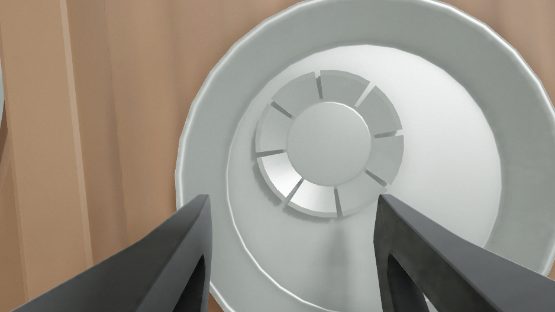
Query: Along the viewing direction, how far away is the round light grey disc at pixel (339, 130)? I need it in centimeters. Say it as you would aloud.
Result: Fifteen centimetres
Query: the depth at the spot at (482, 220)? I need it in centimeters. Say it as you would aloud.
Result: Fifteen centimetres
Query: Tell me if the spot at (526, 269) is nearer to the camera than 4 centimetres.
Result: No
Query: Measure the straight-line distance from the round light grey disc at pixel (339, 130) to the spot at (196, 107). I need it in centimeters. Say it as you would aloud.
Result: Four centimetres
